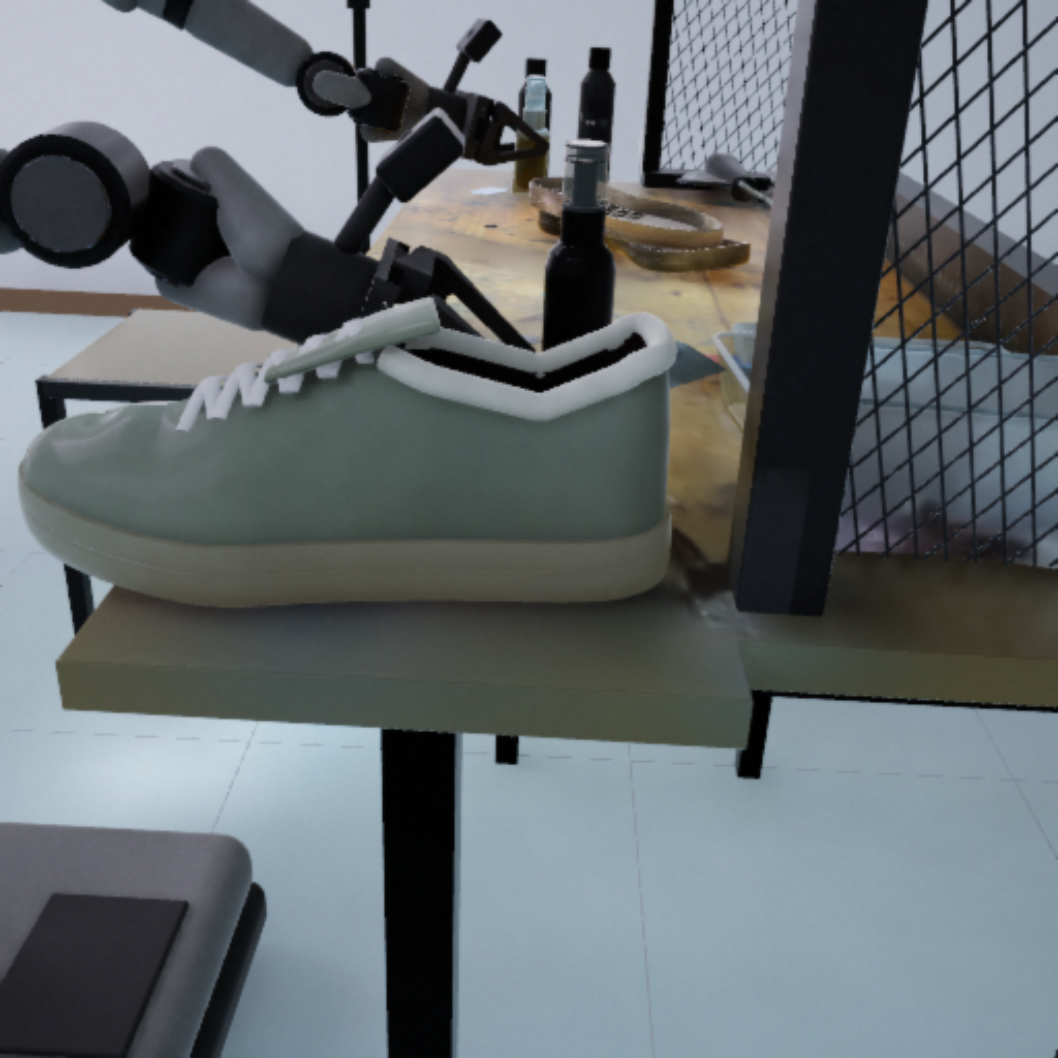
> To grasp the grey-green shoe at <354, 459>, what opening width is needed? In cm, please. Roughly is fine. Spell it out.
eleven centimetres
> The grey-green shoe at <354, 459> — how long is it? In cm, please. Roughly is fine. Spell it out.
twenty-six centimetres
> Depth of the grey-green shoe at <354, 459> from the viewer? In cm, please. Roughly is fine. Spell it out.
forty-four centimetres
